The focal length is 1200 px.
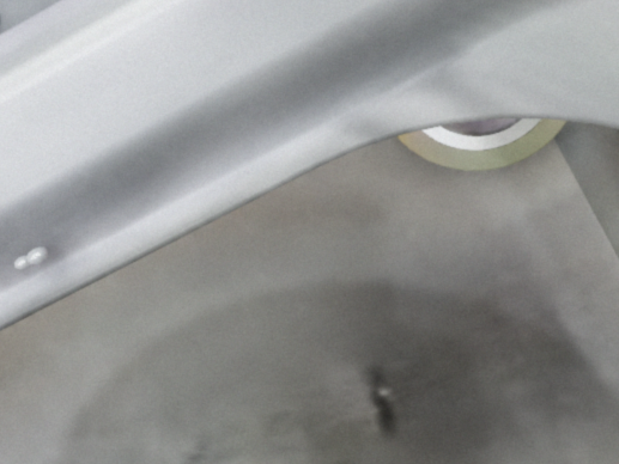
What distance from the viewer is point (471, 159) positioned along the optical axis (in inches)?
10.50

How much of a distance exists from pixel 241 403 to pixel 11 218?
180 millimetres

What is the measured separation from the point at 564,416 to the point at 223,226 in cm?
10.3

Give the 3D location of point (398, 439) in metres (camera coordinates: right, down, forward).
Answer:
(0.024, 0.055, 0.321)

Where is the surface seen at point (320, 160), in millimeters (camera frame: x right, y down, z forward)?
(1, -8, 143)

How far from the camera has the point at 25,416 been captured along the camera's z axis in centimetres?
32.2

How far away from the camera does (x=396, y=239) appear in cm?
29.3

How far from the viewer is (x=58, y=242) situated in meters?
0.149

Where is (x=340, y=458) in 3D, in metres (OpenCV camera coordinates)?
(0.008, 0.061, 0.326)

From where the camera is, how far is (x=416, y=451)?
1.058 feet

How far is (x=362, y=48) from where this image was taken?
0.134 m

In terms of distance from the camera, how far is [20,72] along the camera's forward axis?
13.6cm

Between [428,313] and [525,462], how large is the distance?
0.053m

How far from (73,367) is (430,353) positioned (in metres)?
0.092

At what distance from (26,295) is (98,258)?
1.1 cm

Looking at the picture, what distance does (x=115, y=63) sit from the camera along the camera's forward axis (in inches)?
5.32

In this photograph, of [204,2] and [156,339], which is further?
[156,339]

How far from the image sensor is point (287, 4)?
0.430 feet

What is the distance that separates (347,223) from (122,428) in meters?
0.086
